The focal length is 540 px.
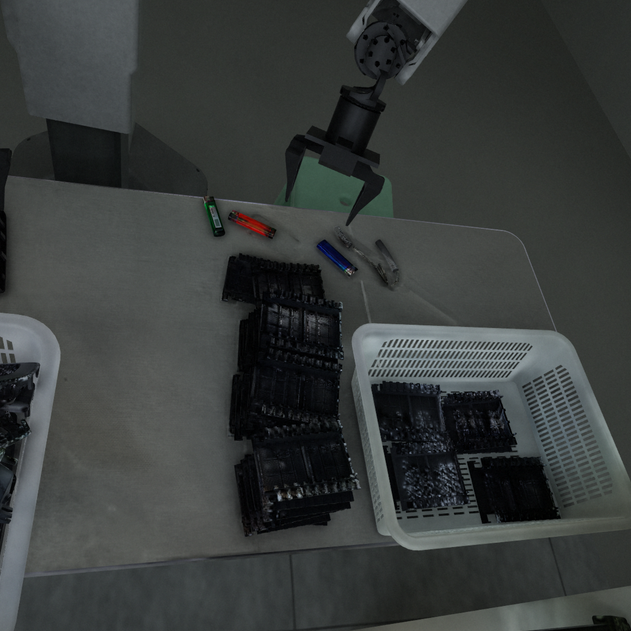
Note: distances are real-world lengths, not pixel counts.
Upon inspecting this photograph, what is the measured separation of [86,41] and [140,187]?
0.53m

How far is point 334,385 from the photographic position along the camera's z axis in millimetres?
735

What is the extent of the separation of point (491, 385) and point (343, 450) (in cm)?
36.9

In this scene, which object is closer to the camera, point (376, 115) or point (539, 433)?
point (376, 115)

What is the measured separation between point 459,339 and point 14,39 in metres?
0.79

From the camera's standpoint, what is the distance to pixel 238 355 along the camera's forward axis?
0.81 meters

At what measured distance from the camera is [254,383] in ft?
2.30

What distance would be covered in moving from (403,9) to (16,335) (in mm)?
609

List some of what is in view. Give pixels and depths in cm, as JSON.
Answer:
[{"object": "white plastic basket", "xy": [622, 505], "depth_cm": 74.6}, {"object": "black rectangular slab", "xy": [468, 424], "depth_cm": 84.0}]

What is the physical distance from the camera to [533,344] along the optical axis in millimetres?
866

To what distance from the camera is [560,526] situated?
2.246 ft

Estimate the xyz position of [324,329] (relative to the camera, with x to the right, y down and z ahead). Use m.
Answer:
(0.013, 0.020, 0.782)

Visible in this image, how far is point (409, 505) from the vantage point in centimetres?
74.9

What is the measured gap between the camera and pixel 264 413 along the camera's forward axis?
0.67 meters

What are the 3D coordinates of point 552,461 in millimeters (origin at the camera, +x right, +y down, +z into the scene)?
(374, 232, 854)

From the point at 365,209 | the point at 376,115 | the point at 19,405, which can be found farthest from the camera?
the point at 365,209

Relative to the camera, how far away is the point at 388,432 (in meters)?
0.79

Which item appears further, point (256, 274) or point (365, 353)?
point (256, 274)
